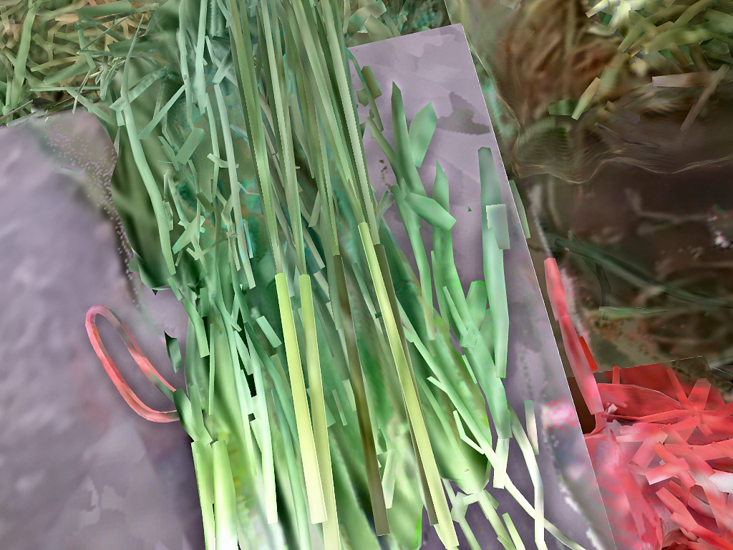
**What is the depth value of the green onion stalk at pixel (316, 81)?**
331 mm

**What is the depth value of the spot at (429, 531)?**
273 mm

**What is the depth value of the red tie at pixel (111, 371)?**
326 mm

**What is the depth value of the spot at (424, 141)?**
357 mm

